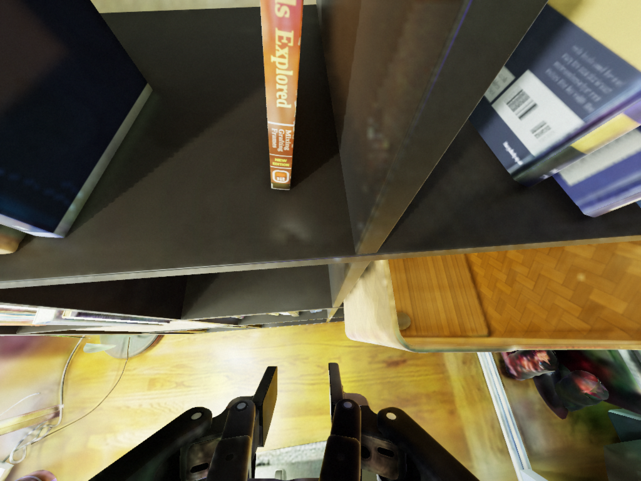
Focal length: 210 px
**Question:** How far from the thin book seen at <285, 32> is the surface at <401, 352>? Use a full sentence.
**Answer:** The vector from the surface at <401, 352> to the thin book seen at <285, 32> has a length of 1287 millimetres.

**Question:** Is the surface at <427, 391> more in the foreground than the surface at <80, 92>?
**Answer:** no

**Question:** distance from camera to the surface at <188, 59>? Use a full sentence.
**Answer:** In camera coordinates, the surface at <188, 59> has a depth of 256 millimetres.

**Question:** how far is it the surface at <427, 391> to the surface at <80, 92>
Use a full sentence.
**Answer:** The surface at <427, 391> and the surface at <80, 92> sit about 1403 millimetres from each other.

**Question:** depth of the thin book seen at <285, 32>
Use a full sentence.
**Answer:** Along the camera's viewing axis, the thin book seen at <285, 32> is 85 millimetres out.

**Question:** How far is the surface at <509, 448> to the surface at <188, 59>? Reply in plain English.
**Answer:** Straight-line distance, the surface at <509, 448> to the surface at <188, 59>: 1660 millimetres.

**Question:** quick check: the surface at <401, 352> or the surface at <342, 416> closer to cam? Use a full sentence.
**Answer:** When the surface at <401, 352> and the surface at <342, 416> are compared by distance to the camera, the closer is the surface at <342, 416>.

**Question:** What is the depth value of the surface at <509, 448>? Use a full sentence.
**Answer:** The camera is separated from the surface at <509, 448> by 944 millimetres.

